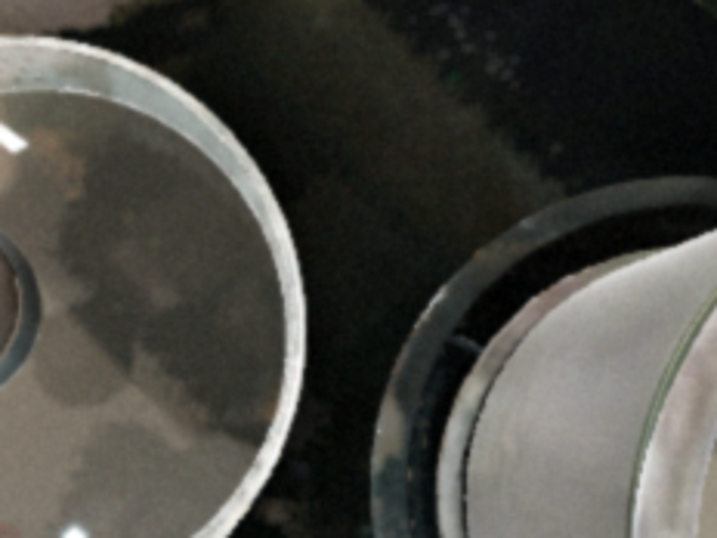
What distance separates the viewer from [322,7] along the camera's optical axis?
0.29 meters

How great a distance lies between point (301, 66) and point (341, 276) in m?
0.09

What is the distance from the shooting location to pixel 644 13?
0.31 m

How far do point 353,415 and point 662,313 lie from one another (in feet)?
0.41

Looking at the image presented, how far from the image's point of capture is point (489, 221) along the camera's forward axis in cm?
28.2

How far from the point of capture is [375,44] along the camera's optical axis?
0.29 metres

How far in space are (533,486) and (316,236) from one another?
12.8cm

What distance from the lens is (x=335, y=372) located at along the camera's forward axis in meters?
0.26

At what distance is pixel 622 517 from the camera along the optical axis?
0.14 meters

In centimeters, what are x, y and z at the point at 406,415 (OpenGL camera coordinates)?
(1.6, -5.6, -25.6)

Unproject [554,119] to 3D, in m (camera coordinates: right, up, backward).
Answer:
(0.070, 0.054, -0.295)

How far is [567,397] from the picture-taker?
0.18 m

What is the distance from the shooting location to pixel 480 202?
283 mm

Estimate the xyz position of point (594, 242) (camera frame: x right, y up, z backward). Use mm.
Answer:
(87, 7, -293)

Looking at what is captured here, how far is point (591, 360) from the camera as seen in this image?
178 mm
